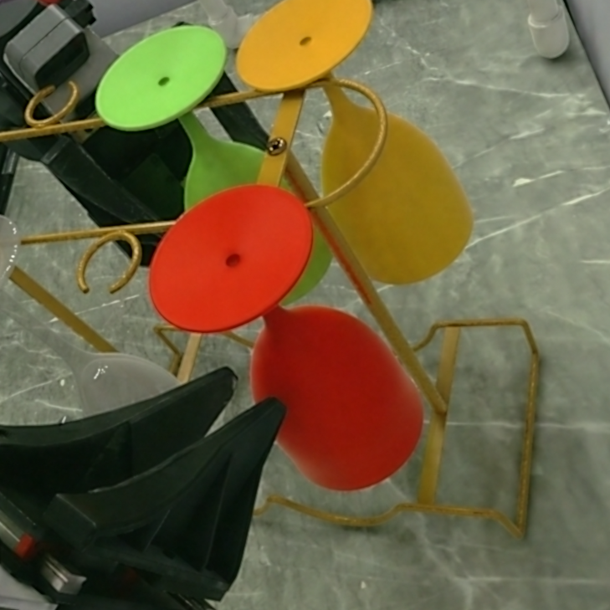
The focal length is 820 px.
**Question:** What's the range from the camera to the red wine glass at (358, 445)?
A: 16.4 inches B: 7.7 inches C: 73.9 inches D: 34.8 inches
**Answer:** A: 16.4 inches

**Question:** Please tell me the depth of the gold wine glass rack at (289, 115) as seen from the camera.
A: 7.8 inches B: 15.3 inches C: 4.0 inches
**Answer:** B: 15.3 inches

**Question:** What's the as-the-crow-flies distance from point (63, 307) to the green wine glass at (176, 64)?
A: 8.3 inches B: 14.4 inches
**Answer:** A: 8.3 inches

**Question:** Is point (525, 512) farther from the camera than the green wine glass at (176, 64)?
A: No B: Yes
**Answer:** B: Yes

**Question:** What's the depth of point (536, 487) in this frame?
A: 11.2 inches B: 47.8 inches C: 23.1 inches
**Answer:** C: 23.1 inches

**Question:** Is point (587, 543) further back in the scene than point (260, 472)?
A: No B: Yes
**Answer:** B: Yes

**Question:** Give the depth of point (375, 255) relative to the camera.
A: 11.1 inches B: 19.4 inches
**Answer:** B: 19.4 inches

